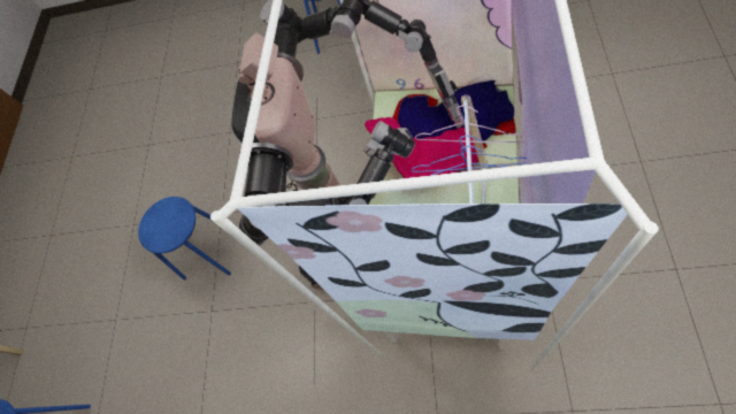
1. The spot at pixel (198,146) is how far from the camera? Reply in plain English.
About 3.23 m.
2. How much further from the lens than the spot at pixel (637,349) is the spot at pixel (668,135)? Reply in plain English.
The spot at pixel (668,135) is farther by 0.40 m.
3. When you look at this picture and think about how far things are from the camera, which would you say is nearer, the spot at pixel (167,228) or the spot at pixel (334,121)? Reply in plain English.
That's the spot at pixel (167,228).
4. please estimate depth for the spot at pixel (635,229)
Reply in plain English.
It's 2.44 m away.
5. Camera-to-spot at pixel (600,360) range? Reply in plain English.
2.22 m.
